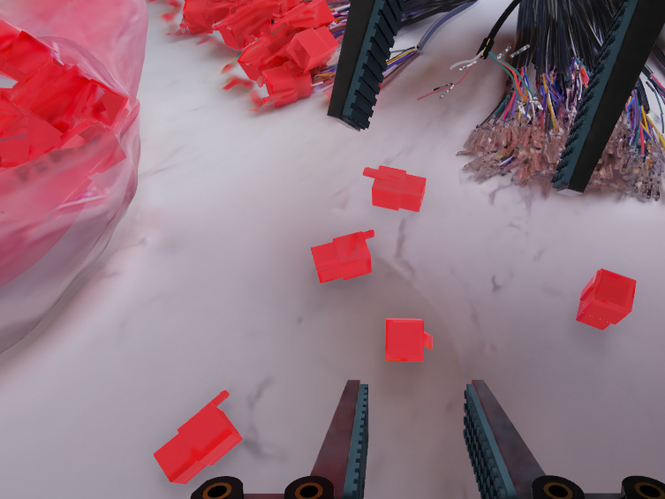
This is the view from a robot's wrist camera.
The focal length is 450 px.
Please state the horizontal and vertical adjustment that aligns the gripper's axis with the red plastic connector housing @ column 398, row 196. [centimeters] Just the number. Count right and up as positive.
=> [-0.5, 7.6]
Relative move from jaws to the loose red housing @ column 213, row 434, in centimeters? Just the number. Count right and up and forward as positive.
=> [-8.3, -1.9, 1.7]
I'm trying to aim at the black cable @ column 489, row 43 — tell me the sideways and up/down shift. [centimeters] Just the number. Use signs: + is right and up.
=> [5.9, 17.8]
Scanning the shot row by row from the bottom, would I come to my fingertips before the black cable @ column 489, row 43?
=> yes
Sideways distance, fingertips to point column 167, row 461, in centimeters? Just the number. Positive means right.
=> -10.0
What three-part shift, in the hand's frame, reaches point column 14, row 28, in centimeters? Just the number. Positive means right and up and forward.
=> [-18.5, 15.5, 6.9]
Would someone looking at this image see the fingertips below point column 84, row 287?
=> yes
